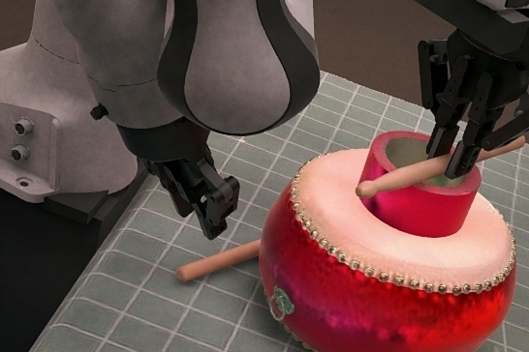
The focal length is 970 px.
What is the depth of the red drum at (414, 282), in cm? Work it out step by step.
True size ≈ 23.1 cm
Endpoints: (264, 222), (504, 318)
Apparent size = √((504 - 264)² + (318 - 222)²) = 258 px
Depth = focal length · true size / apparent size = 970 · 23.1 / 258 = 86.8 cm
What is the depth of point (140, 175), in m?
1.05
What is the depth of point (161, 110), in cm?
70.7
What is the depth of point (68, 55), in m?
0.89
